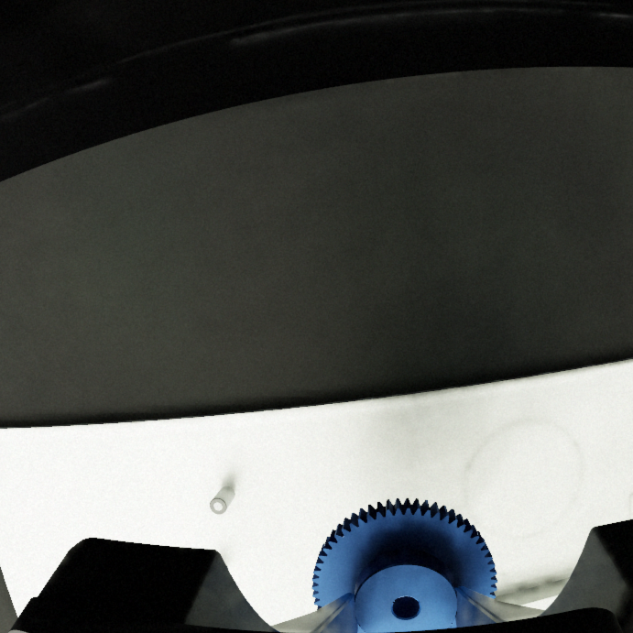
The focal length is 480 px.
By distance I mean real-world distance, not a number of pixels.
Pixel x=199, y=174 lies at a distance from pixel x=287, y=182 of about 45 millimetres.
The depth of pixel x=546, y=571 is 203 millimetres.
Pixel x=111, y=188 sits 231 millimetres from the camera.
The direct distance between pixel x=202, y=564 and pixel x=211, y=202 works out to 203 millimetres.
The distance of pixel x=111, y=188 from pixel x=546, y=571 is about 298 millimetres.
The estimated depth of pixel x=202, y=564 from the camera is 46 millimetres.
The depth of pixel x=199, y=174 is 229 millimetres.
